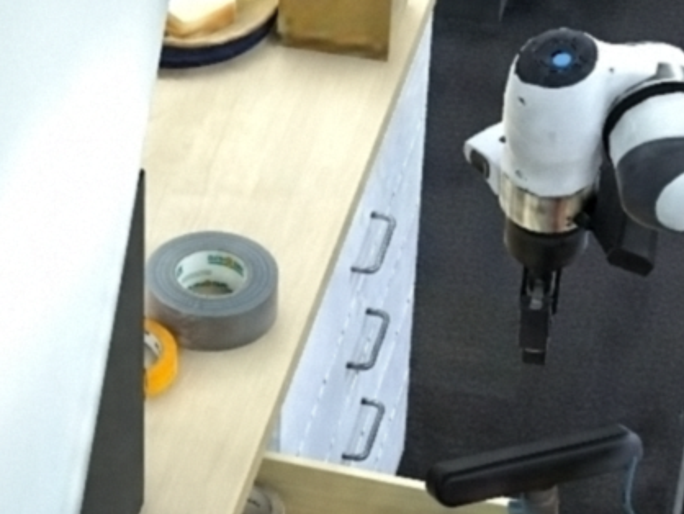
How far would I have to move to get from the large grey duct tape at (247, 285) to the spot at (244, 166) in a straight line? About 0.27m.
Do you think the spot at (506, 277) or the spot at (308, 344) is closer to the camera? The spot at (308, 344).
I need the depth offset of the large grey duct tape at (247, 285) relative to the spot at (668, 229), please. About 0.61m.
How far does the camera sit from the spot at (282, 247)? About 3.44m.
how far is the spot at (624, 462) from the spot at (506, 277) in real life About 2.31m.
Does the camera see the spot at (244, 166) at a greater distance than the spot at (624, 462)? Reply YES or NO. YES.
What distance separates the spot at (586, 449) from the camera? About 2.50m.
